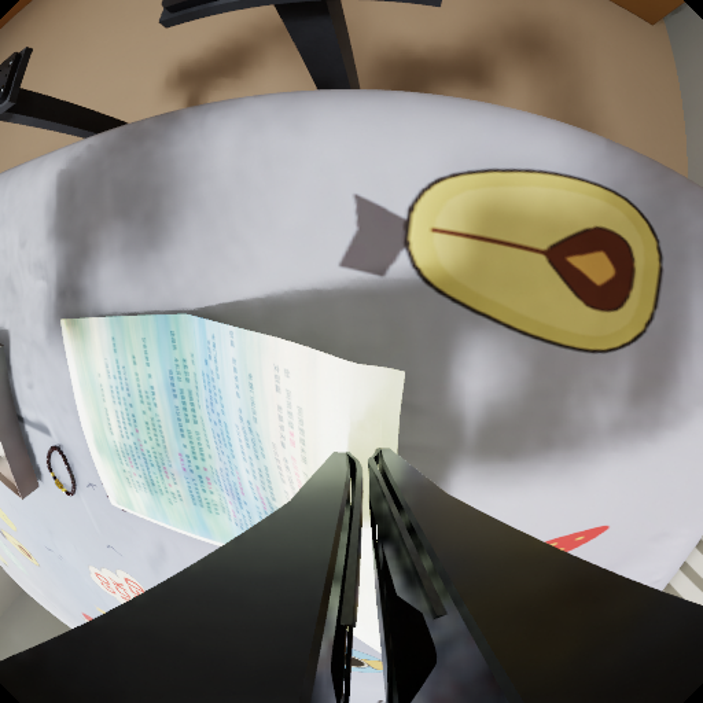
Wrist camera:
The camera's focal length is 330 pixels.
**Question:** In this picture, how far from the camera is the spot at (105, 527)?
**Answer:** The distance between the lens and the spot at (105, 527) is 10.5 inches.

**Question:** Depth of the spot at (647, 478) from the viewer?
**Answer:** The camera is separated from the spot at (647, 478) by 5.7 inches.

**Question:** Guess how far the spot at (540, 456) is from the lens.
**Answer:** Seen from the camera, the spot at (540, 456) lies at a depth of 6.1 inches.

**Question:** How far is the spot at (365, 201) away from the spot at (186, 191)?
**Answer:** The 3D distance between the spot at (365, 201) and the spot at (186, 191) comes to 4.1 inches.

